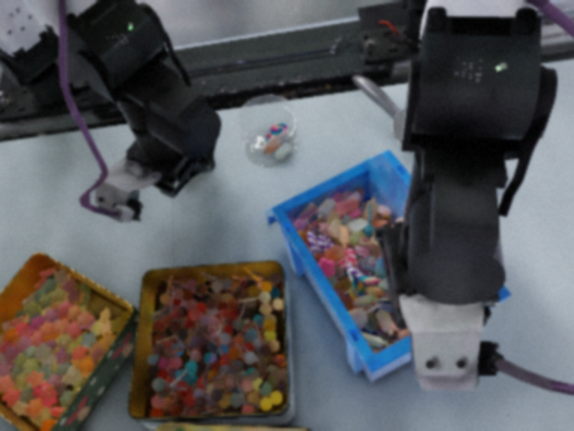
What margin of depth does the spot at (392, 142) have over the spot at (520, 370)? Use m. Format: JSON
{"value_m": 0.388}
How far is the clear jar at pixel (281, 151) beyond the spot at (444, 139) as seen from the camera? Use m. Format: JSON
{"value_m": 0.351}
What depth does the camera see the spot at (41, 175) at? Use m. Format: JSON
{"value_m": 0.765}
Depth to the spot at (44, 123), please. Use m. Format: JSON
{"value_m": 0.821}
